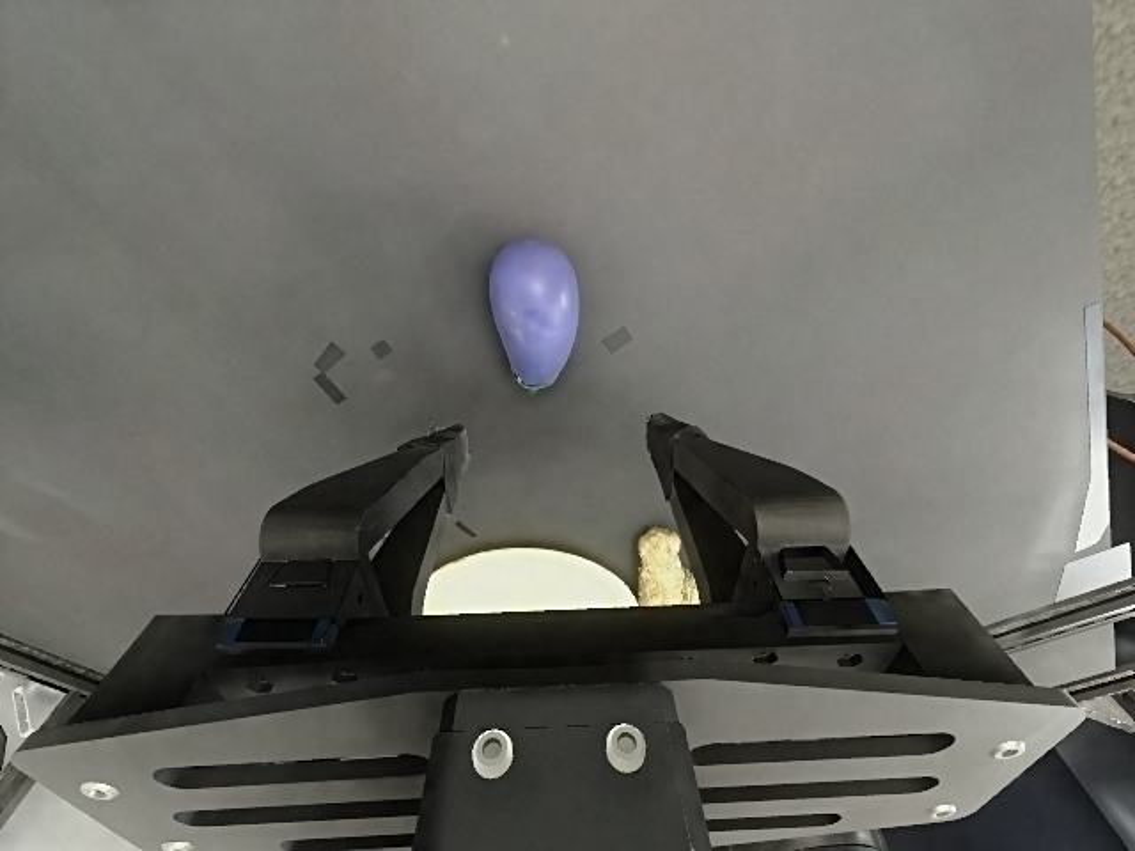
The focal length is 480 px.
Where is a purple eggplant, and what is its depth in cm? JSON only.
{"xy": [520, 302], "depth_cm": 19.5}
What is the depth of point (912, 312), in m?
0.245
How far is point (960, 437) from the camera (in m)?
0.292
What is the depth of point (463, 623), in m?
0.087
